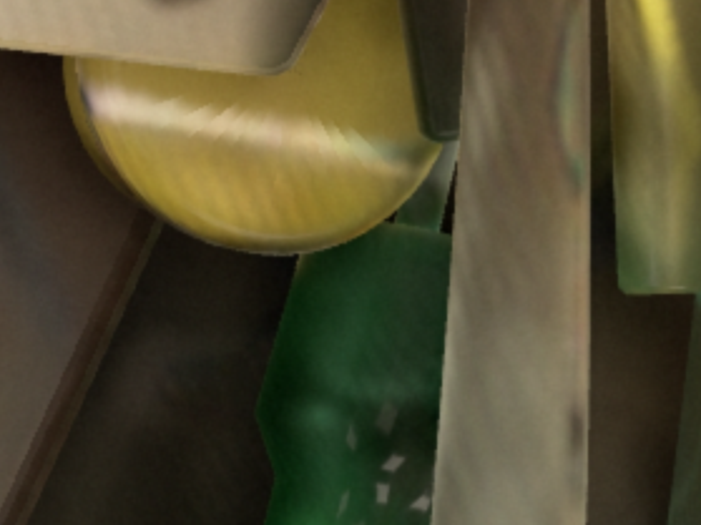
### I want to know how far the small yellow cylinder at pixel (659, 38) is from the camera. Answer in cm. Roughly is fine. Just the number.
15

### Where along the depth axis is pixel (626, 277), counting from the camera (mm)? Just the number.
148

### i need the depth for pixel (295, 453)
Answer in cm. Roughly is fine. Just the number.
13

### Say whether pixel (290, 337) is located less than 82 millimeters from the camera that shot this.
no

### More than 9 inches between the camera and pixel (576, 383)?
no

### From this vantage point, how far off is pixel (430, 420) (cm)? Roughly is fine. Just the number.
13

